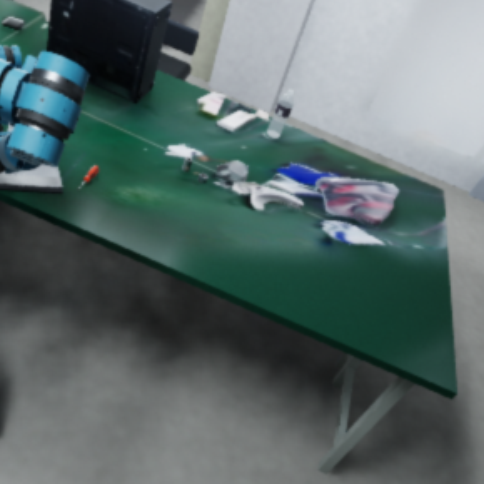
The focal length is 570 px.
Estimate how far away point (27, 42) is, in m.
2.413
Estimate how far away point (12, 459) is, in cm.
197.7
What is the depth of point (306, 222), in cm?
207.2
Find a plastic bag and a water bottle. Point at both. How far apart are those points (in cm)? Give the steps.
Plastic bag: pixel (364, 201), depth ≈ 216.3 cm
Water bottle: pixel (276, 127), depth ≈ 238.2 cm
Gap in the image plane ≈ 45.8 cm
Depth gap = 238.2 - 216.3 = 21.9 cm
Distance = √(gap in the image plane² + depth gap²) = √(45.8² + 21.9²) = 50.8 cm
